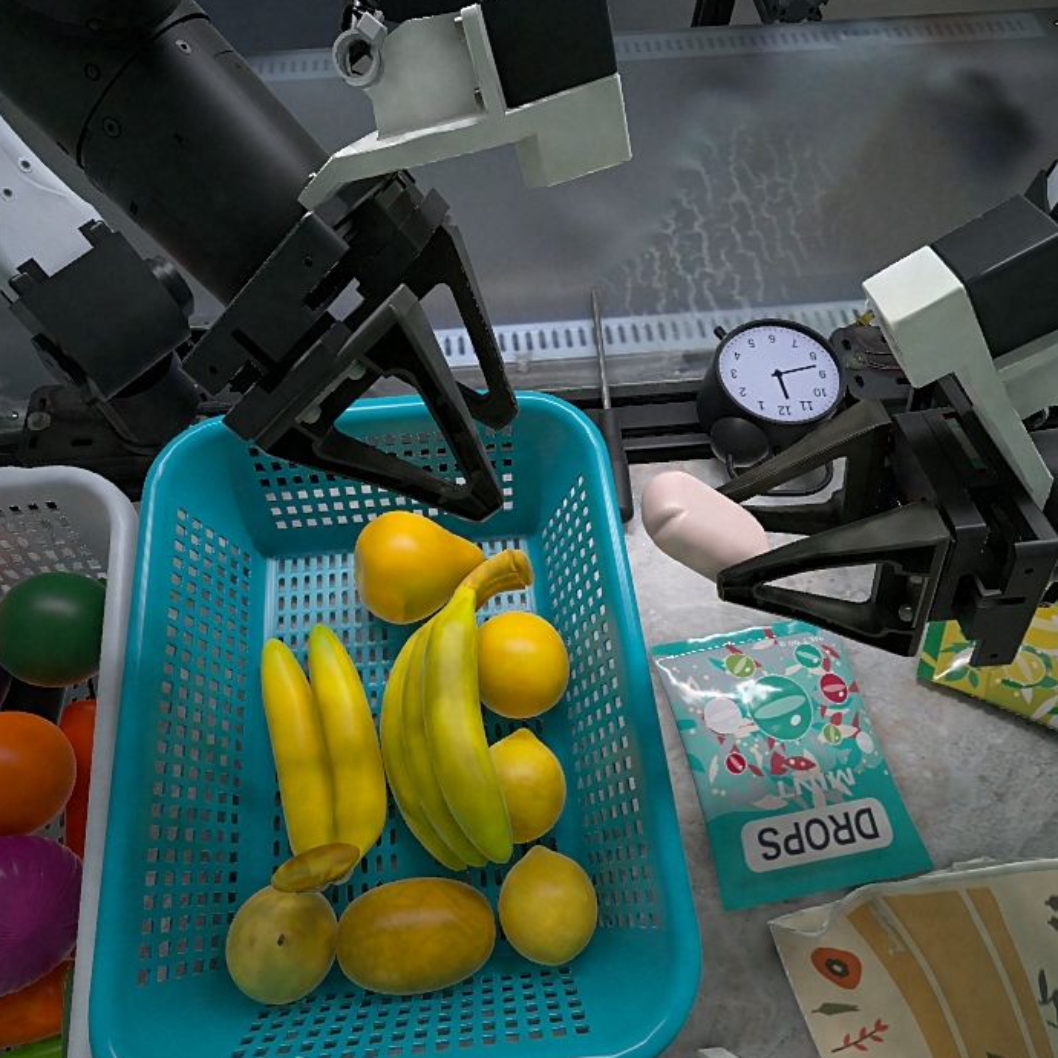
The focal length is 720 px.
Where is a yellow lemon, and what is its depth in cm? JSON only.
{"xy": [535, 887], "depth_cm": 37.5}
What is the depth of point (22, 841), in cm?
36.2
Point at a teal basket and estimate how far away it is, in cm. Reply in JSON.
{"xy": [195, 1035], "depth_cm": 33.9}
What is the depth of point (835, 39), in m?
0.750
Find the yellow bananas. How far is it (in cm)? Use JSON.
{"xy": [331, 827], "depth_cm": 38.8}
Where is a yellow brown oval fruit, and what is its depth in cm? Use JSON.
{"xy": [453, 922], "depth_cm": 36.8}
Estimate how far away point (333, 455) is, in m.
0.223
